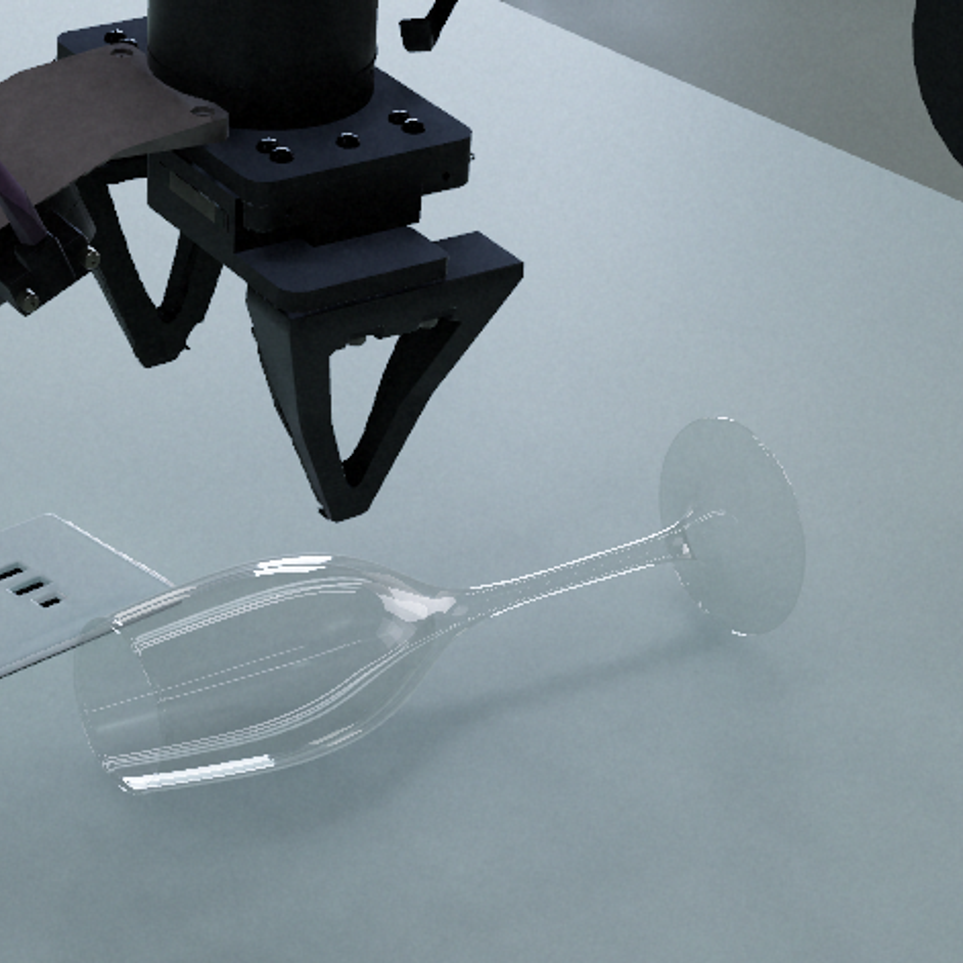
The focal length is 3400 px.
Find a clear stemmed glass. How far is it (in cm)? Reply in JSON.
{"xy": [348, 624], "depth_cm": 92.0}
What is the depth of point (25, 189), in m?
0.809
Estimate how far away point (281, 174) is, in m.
0.807
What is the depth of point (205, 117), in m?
0.819
